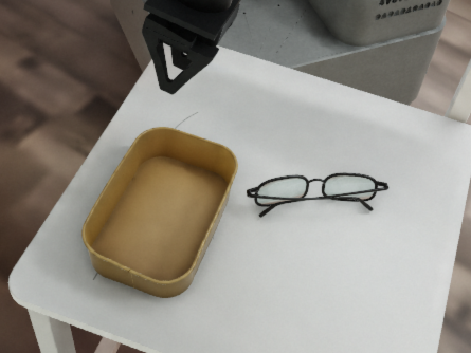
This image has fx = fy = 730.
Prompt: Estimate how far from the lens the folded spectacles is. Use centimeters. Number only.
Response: 77.1

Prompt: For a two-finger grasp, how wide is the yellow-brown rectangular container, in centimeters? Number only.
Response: 11.4

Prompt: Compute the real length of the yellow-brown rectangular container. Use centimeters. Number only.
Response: 17.2

